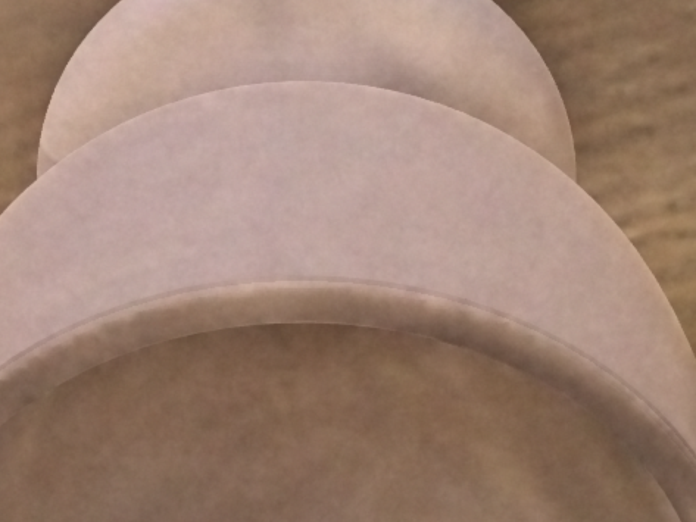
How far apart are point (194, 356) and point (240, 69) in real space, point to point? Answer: 2 centimetres.
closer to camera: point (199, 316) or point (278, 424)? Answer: Point (199, 316).
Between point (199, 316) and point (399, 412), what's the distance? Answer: 4 centimetres.
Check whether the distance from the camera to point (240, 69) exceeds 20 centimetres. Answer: No.
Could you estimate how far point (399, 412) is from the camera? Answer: 12 centimetres.
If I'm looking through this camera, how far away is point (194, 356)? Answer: 12 centimetres.
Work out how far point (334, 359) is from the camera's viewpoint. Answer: 12 centimetres.
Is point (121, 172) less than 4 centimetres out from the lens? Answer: No.
